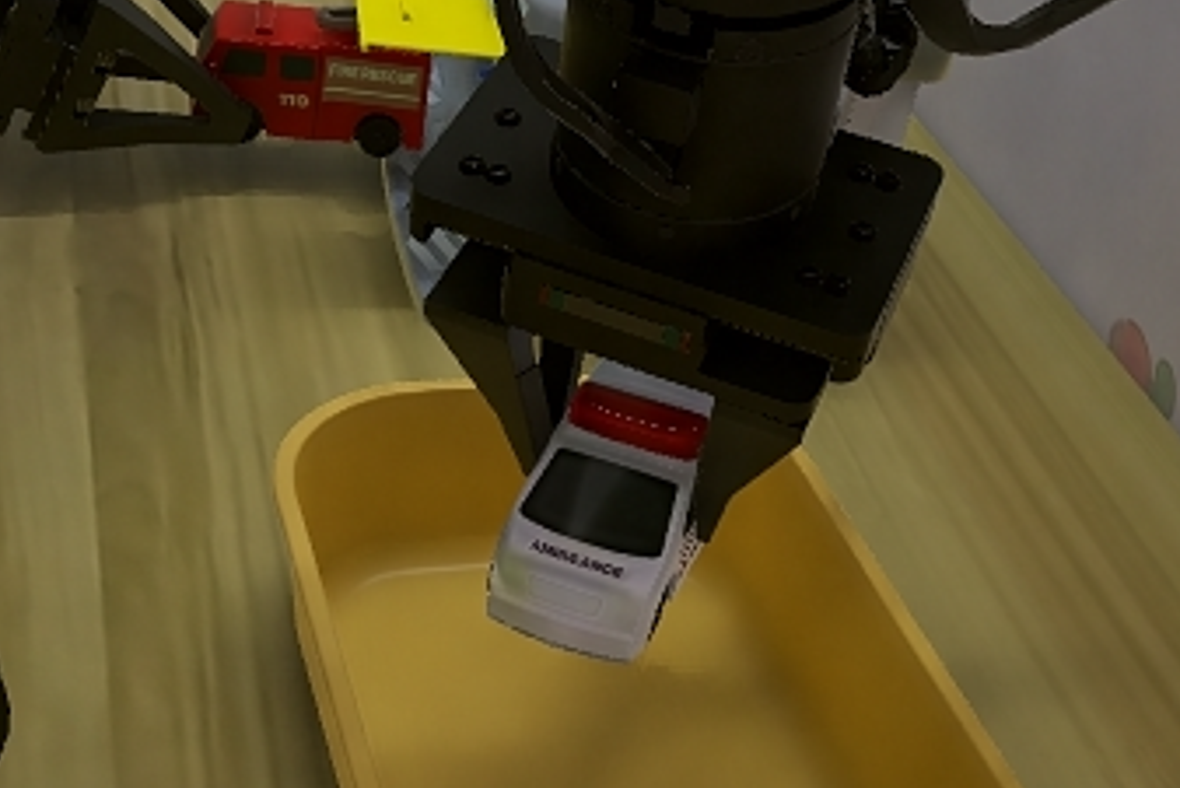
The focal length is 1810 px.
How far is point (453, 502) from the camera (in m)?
0.572
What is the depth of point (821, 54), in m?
0.339
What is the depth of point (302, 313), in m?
0.685
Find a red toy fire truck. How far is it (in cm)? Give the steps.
Pixel: (292, 75)
Endpoints: (203, 64), (427, 89)
Size in the image = sqrt((427 - 203)^2 + (89 - 64)^2) = 225 px
True size ≈ 8.8 cm
Distance from the camera = focal length * true size / size in the image = 1810 * 8.8 / 225 = 70.8 cm
